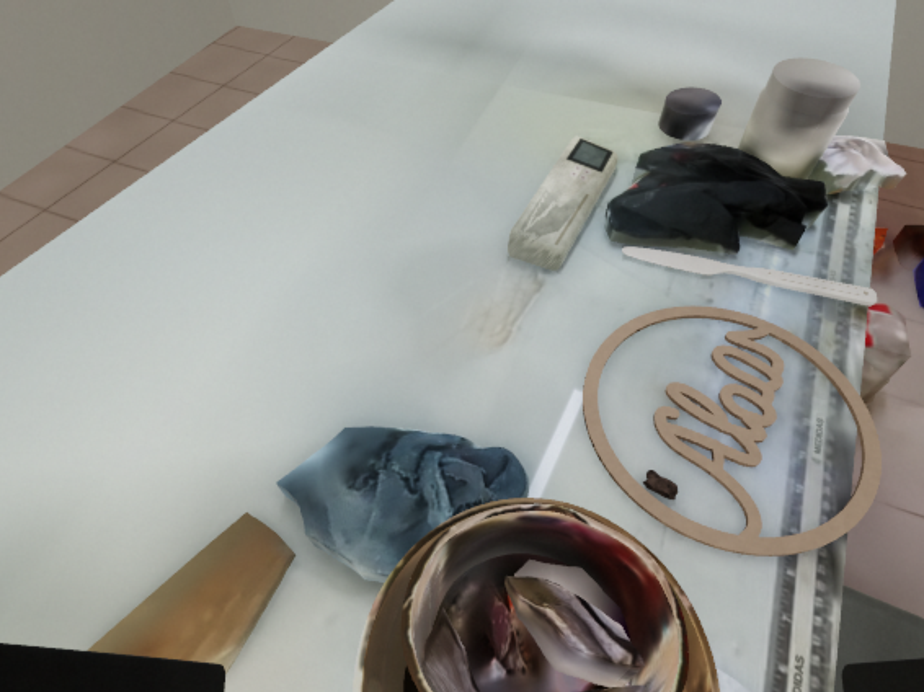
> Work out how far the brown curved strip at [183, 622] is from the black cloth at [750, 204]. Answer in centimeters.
47.7 centimeters.
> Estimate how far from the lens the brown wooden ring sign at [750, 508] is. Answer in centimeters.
30.1 centimeters.
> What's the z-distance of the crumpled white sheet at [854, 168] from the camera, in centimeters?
45.6 centimeters.
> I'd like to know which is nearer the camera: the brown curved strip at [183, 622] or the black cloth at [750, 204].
The brown curved strip.
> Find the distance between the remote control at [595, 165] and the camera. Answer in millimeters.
467 millimeters.
